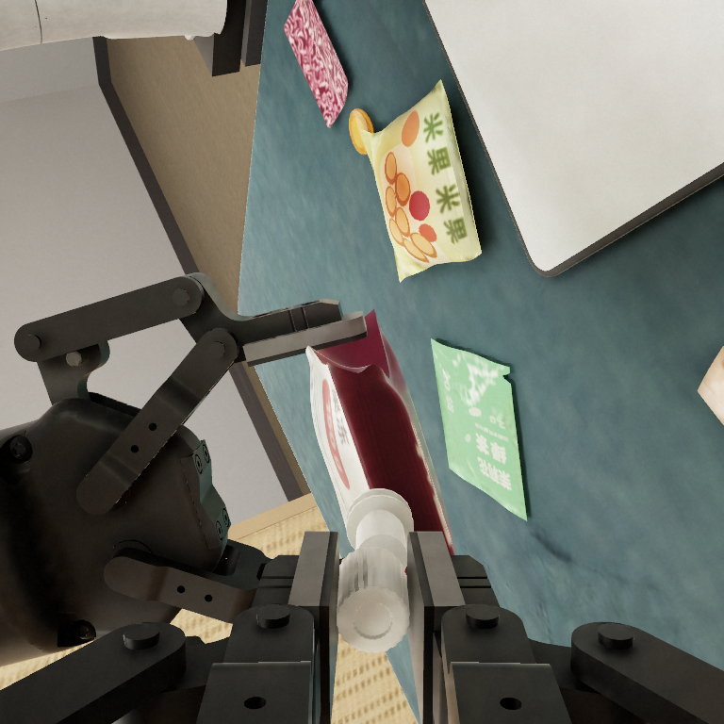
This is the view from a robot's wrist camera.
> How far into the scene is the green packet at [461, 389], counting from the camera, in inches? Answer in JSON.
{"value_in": 20.3}
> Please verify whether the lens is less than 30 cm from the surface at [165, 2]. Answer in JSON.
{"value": false}
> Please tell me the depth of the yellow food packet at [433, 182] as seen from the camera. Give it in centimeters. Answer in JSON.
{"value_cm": 43.8}
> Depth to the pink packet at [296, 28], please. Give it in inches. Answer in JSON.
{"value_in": 22.8}
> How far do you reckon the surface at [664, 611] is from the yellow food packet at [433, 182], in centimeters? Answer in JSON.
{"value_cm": 24.7}
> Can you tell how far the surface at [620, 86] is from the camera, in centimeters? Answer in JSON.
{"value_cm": 31.8}
